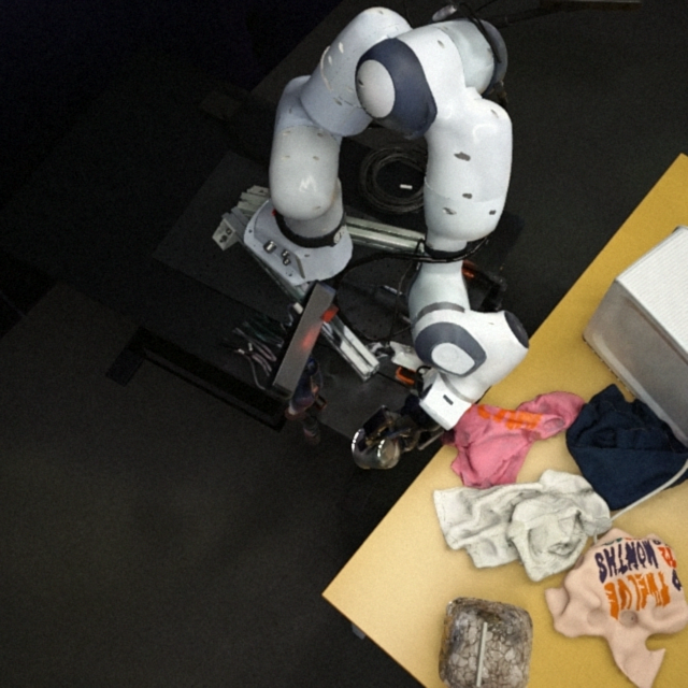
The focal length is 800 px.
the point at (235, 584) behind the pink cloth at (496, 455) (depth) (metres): 0.67
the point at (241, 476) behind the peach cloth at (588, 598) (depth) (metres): 0.91
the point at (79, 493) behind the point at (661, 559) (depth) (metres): 0.89
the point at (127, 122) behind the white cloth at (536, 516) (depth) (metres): 0.38
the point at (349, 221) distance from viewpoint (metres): 1.65
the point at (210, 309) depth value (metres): 1.63
